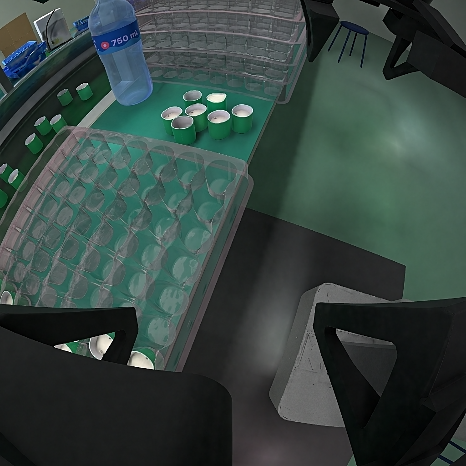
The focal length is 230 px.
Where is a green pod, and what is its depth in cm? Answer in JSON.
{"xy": [218, 119], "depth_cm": 29.7}
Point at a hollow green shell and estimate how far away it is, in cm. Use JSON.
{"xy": [187, 129], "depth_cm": 27.9}
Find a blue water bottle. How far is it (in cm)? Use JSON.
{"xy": [105, 26], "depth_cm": 19.5}
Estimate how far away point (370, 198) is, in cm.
115.8
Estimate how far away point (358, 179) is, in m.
1.206
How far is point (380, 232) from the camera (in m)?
1.077
